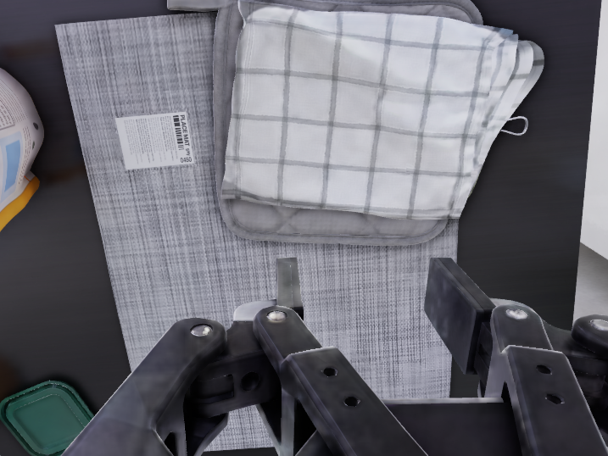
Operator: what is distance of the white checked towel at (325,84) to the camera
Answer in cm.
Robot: 39.2
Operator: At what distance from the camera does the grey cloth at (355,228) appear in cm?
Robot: 44.0
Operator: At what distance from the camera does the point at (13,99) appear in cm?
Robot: 36.1
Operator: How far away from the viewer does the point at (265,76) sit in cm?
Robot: 38.6
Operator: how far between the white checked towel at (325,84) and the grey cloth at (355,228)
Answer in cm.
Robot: 12.9
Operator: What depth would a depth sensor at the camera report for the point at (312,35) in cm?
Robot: 37.7
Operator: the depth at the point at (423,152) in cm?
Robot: 41.5
